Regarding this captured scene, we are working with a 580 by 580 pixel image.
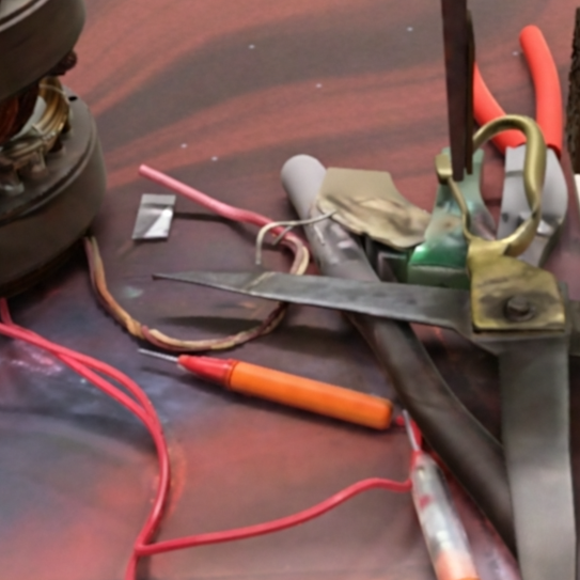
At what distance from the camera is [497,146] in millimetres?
489

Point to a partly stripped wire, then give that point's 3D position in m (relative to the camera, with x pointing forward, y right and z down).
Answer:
[93,253], at (0.442, -0.073, -0.013)

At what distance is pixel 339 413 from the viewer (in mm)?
370

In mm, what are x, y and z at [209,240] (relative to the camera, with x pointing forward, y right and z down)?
(456, -31, -19)

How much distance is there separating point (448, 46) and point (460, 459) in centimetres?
12.4

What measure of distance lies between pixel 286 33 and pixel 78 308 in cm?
21.4

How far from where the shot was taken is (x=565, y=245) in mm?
434

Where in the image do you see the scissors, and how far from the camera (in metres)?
[504, 293], 0.373 metres

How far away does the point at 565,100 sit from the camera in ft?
1.682

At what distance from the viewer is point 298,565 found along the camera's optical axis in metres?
0.332

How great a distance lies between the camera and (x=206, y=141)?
51.2 centimetres

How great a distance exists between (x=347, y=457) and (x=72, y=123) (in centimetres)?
17.6

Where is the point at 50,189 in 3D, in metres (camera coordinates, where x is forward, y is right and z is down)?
(0.418, -0.083, -0.035)

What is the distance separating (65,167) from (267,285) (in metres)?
0.087

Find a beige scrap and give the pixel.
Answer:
(405, 228)

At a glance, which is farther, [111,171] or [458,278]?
[111,171]

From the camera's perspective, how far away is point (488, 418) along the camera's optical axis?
37.0 centimetres

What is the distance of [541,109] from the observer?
489 mm

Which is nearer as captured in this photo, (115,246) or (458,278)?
(458,278)
